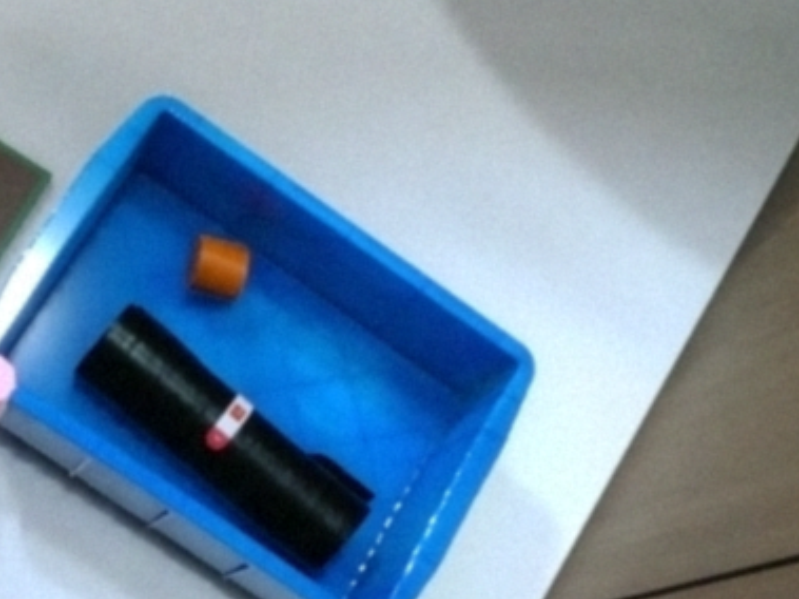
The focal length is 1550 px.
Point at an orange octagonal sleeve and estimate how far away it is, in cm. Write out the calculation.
Position in the image: (216, 260)
Opposite edges: (187, 261), (246, 276)
Span in the image = sqrt((246 - 187)**2 + (276 - 261)**2) = 61 px
Physical span ~ 3.3 cm
Distance = focal length * physical span / span in the image = 1550 * 3.3 / 61 = 83.9 cm
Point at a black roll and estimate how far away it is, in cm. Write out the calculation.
Position in the image: (291, 496)
Opposite edges: (99, 337), (349, 538)
Span in the image = sqrt((349 - 99)**2 + (538 - 337)**2) = 321 px
Physical span ~ 16.0 cm
Distance = focal length * physical span / span in the image = 1550 * 16.0 / 321 = 77.3 cm
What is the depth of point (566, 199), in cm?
91.2
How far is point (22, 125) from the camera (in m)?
0.822
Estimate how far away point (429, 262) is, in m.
0.877
